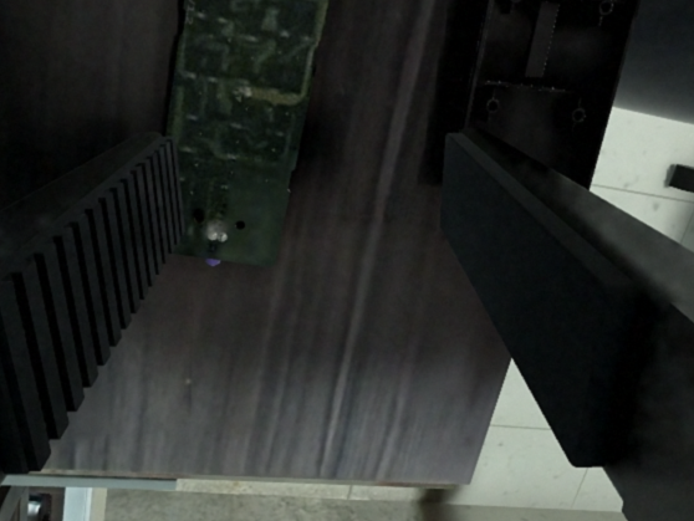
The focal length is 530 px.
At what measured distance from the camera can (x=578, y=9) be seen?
15.1cm

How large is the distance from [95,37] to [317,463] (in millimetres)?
163

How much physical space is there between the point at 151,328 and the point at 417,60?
11.8 centimetres

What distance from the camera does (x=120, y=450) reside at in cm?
18.9

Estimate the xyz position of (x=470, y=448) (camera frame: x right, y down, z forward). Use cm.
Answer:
(4.7, 7.1, 22.0)

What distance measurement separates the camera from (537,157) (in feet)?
0.56

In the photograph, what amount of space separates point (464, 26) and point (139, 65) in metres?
0.09

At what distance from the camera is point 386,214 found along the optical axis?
17.2cm

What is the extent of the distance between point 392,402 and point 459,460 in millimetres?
42

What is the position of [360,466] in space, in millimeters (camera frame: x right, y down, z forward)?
(4, 76, 213)

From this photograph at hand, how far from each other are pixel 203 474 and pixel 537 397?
166 mm

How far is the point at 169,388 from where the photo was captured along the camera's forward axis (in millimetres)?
183

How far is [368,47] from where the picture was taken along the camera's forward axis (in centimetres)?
14.9

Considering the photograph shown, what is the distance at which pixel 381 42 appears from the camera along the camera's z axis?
0.15 metres

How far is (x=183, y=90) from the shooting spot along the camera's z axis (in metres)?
0.14

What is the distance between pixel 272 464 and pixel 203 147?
12.2cm

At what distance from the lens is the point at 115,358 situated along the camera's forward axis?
174mm

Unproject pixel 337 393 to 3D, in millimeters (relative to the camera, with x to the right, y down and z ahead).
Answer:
(-4, 46, 197)
